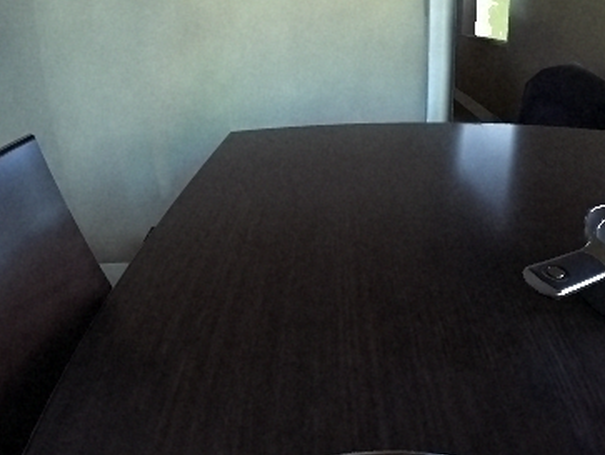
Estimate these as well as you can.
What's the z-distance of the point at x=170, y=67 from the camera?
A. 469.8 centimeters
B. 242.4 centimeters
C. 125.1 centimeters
C. 125.1 centimeters
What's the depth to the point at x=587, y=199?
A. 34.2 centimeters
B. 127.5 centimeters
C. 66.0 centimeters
A. 34.2 centimeters
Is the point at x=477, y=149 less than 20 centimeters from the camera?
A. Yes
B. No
B. No
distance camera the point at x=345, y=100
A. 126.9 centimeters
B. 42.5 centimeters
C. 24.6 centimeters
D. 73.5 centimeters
A. 126.9 centimeters
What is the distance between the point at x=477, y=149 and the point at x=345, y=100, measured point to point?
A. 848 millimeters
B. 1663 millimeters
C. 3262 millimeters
A. 848 millimeters
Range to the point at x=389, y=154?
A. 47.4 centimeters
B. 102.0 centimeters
A. 47.4 centimeters
